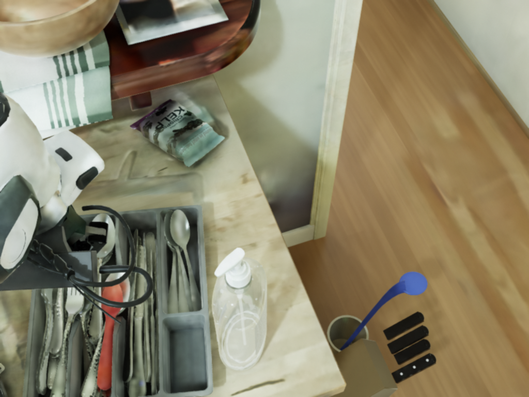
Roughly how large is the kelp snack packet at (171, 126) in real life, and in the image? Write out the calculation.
True span ≈ 12.4 cm
Opposite edges: (150, 112), (207, 152)
Span in pixels = √((207 − 150)² + (152 − 112)²) = 70 px
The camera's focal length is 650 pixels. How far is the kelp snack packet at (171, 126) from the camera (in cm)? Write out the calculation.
Distance from the camera = focal length × true span ÷ span in pixels = 650 × 12.4 ÷ 70 = 115.1 cm
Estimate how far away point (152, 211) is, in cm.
104.3
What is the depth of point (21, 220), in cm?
60.5
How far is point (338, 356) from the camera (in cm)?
167.4
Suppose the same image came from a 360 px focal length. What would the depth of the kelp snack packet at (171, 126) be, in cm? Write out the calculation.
Distance from the camera = focal length × true span ÷ span in pixels = 360 × 12.4 ÷ 70 = 63.8 cm
